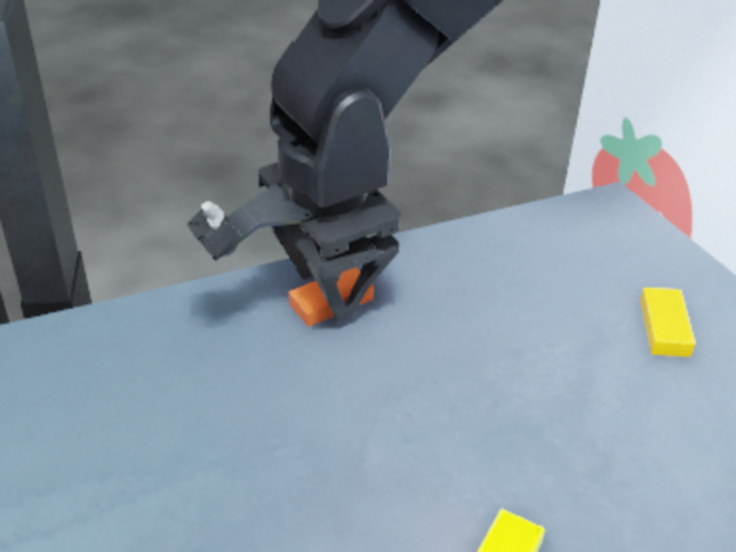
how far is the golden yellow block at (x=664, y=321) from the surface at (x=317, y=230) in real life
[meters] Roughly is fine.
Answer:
0.3 m
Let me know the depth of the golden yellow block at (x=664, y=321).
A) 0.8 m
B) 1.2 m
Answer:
A)
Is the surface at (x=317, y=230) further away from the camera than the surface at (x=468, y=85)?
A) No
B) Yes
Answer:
A)
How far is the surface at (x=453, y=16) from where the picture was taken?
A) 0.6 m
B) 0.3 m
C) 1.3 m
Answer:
A)
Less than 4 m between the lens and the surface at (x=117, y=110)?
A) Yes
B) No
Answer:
A)
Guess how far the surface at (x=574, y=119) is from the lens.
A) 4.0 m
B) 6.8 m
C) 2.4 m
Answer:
C)
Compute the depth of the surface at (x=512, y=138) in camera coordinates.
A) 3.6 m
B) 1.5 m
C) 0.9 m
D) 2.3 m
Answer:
D)
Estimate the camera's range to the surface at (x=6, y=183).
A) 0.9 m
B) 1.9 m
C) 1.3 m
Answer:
A)
